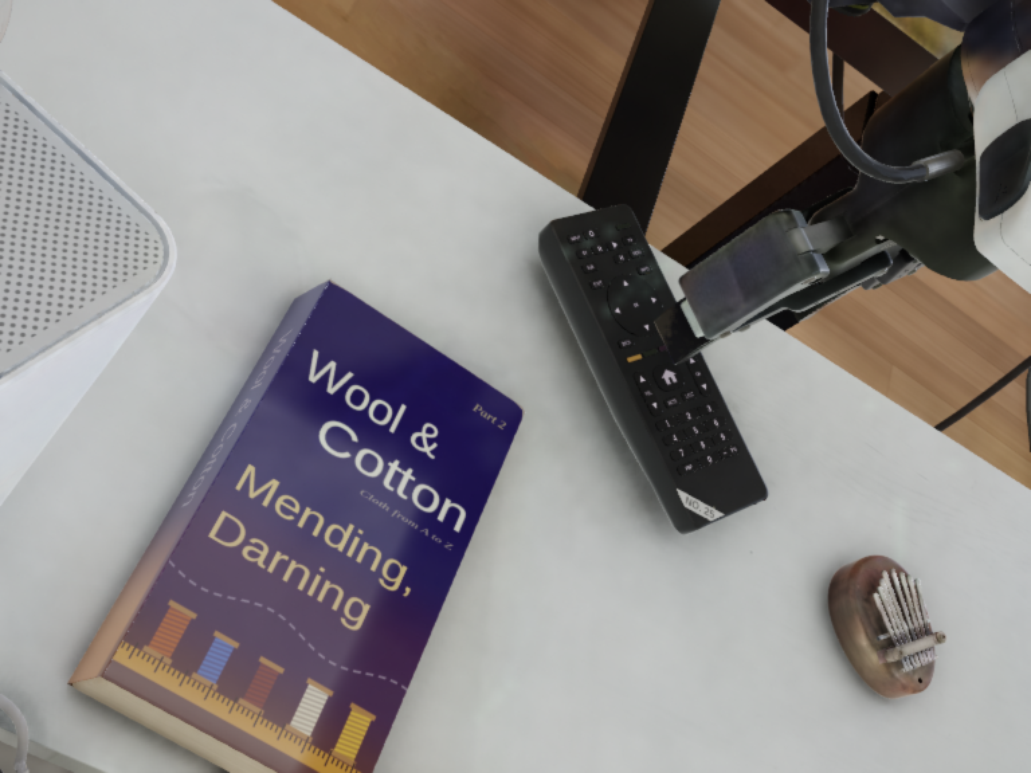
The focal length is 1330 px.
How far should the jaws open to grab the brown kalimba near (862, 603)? 4.9 centimetres
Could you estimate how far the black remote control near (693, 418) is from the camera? 63.3 centimetres
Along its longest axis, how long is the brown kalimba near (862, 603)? 7.1 centimetres
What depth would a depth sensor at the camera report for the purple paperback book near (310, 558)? 50.7 centimetres
